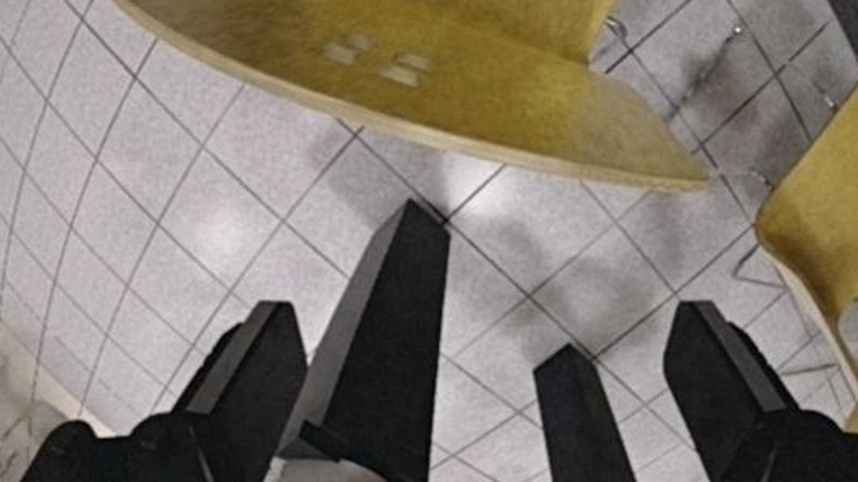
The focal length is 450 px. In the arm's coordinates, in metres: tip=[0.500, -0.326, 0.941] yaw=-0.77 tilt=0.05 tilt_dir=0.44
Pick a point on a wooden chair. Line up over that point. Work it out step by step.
Wooden chair: at (400, 20)
Going straight down, the gripper lands at: (472, 85)
Gap right in the picture ≈ -0.061 m
Gap up in the picture ≈ 0.094 m
Picture right, in the arm's axes = (cos(yaw), sin(yaw)) = (cos(-0.77), sin(-0.77)) = (0.718, -0.696)
Picture up, in the arm's axes = (-sin(yaw), cos(yaw)) = (0.696, 0.718)
Move = gap right × picture right + gap up × picture up = -0.061 × (0.718, -0.696) + 0.094 × (0.696, 0.718) = (0.022, 0.110) m
Goal = tip + move = (0.500, -0.326) + (0.022, 0.110) = (0.522, -0.216) m
Length of the move = √(0.022² + 0.110²) = 0.112 m
Lined up to begin with (within 0.02 m)? 0.112 ≥ 0.02, so no
